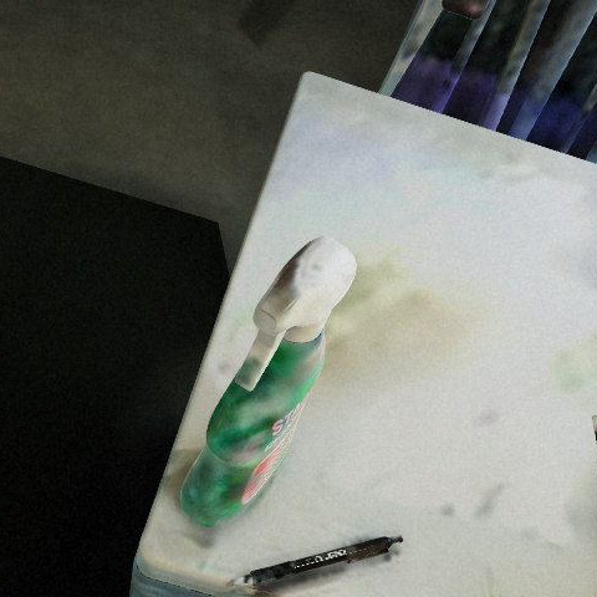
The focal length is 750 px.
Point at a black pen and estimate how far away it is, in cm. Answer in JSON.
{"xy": [362, 549], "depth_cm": 58.7}
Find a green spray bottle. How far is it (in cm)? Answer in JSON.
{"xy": [228, 472], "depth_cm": 52.3}
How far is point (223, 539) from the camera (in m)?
0.576
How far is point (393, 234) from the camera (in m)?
0.861
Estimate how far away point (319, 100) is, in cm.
100.5
